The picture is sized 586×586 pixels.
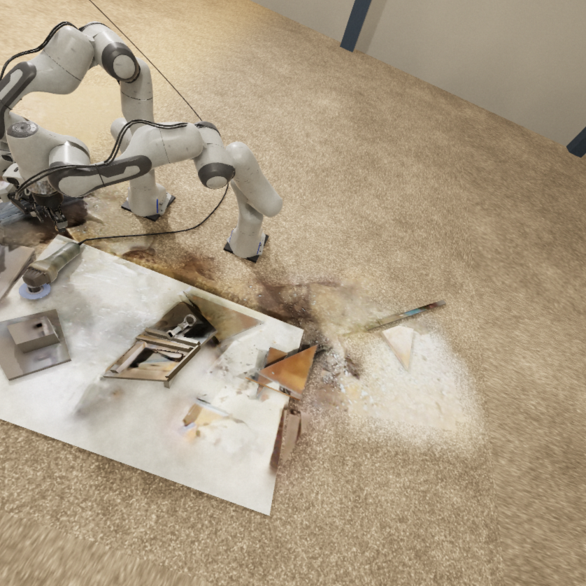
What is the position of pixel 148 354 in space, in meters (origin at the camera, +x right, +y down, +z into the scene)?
(-0.510, 0.220, 1.165)

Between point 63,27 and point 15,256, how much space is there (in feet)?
2.638

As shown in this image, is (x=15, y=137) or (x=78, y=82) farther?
(x=78, y=82)

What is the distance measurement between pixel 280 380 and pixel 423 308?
0.929 meters

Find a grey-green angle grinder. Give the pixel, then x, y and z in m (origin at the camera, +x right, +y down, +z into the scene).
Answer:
(30,289), at (-0.955, -0.012, 1.214)

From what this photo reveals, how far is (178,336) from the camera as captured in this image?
120.3 cm

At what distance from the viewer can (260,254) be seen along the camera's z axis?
166.0 cm

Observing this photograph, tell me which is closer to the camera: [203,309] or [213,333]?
[213,333]

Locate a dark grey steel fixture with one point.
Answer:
(32, 342)

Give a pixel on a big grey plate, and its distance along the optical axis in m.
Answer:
(9, 263), 1.271 m

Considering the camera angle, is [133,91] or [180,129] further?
[133,91]

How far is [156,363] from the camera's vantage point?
44.31 inches

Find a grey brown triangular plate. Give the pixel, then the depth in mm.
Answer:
(224, 322), 1371 mm

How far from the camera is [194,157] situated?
108.0 cm

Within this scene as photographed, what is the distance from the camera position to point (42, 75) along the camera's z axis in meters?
1.011

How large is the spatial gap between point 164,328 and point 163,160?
1.974 feet

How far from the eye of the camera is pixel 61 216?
1051mm

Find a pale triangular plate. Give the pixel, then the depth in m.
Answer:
[394, 340], 1.571 m

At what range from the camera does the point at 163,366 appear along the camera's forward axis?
43.85 inches

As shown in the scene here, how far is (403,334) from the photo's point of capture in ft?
5.276

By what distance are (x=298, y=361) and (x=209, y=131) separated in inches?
34.76

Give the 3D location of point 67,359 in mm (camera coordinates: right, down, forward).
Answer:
(-765, 229, 1121)
